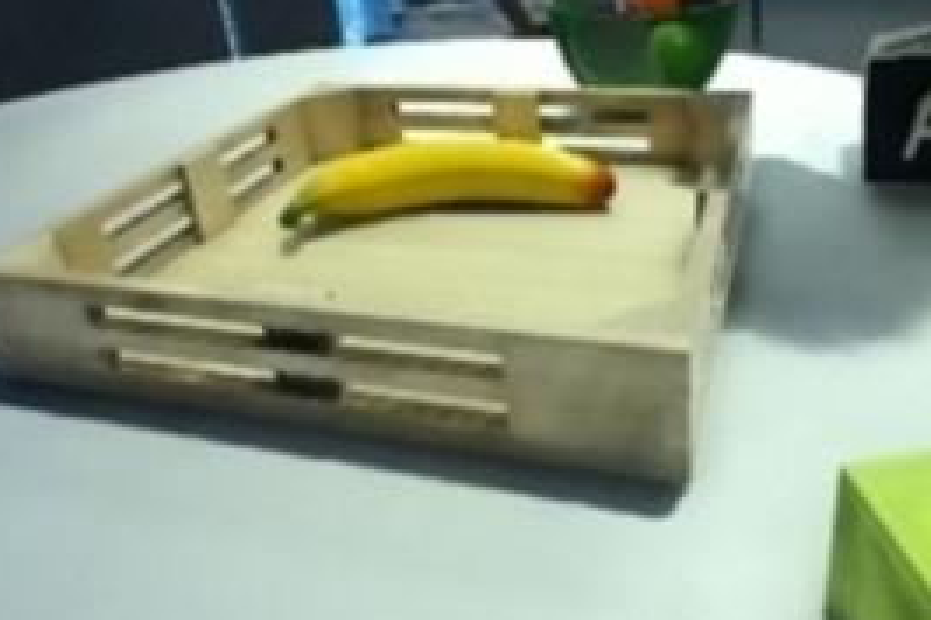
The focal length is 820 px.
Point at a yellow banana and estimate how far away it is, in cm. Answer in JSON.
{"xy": [334, 190], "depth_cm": 45.5}
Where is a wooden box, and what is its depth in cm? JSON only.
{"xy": [516, 292], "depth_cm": 38.7}
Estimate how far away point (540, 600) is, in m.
0.235
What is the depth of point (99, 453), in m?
0.308
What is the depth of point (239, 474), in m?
0.292
